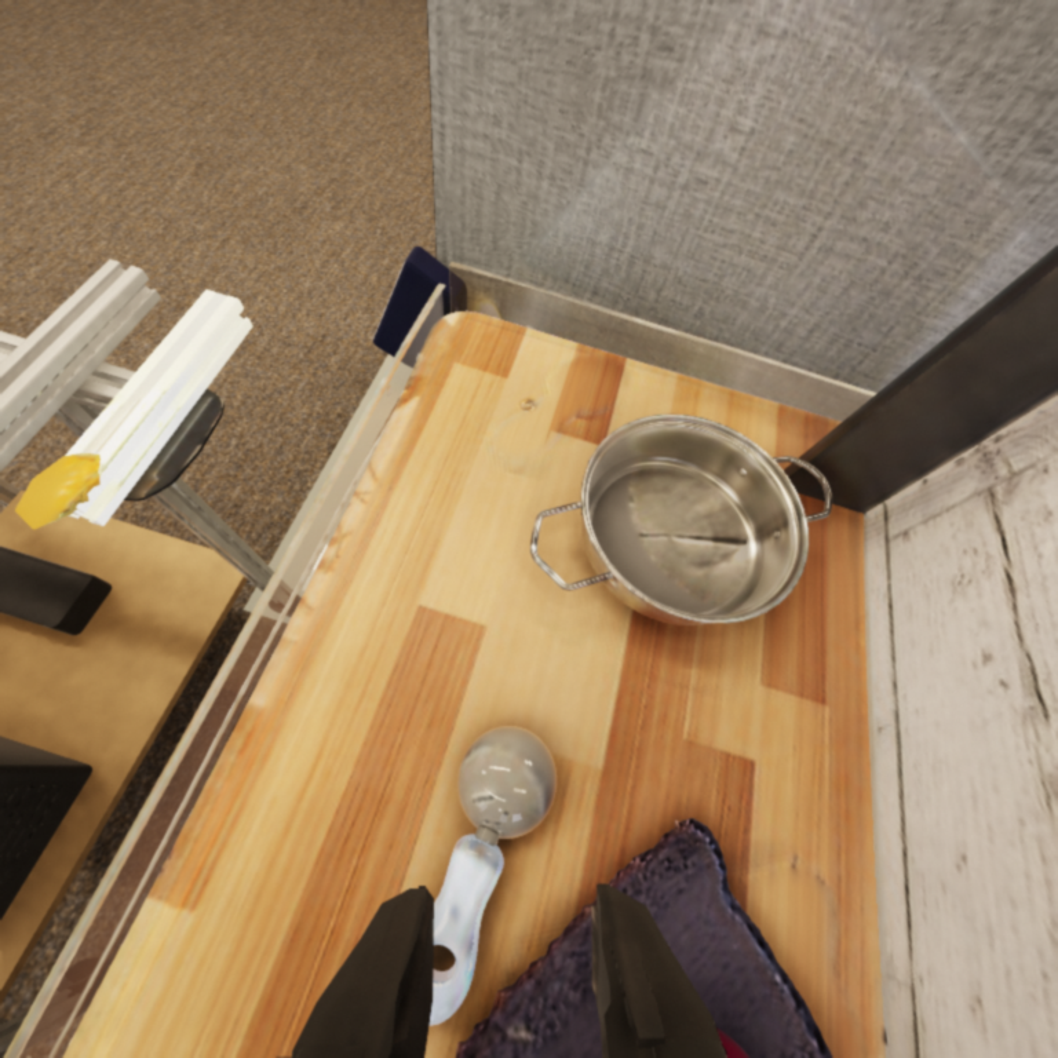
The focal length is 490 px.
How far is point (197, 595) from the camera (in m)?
0.546
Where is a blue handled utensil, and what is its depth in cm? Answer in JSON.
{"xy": [500, 773], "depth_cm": 16.6}
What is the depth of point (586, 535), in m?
0.216
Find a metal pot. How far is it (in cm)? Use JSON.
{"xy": [722, 518], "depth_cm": 24.2}
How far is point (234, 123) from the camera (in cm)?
120.1
